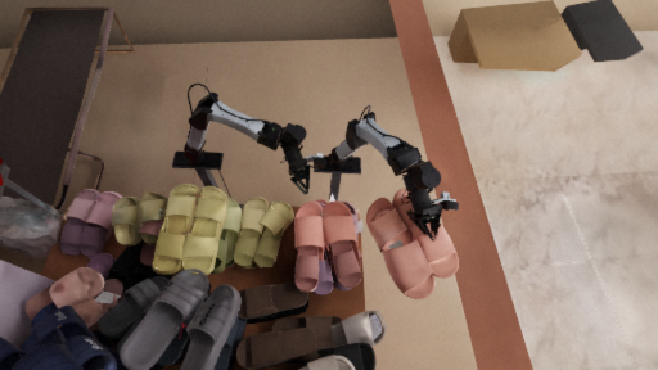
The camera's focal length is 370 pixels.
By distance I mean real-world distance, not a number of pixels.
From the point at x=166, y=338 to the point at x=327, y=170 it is 0.89 m.
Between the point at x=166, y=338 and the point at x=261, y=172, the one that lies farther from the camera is the point at x=261, y=172.
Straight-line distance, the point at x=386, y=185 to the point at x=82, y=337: 1.85 m.
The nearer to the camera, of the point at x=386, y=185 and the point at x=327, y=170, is the point at x=327, y=170.
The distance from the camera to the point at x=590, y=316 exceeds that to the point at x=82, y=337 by 1.08 m.
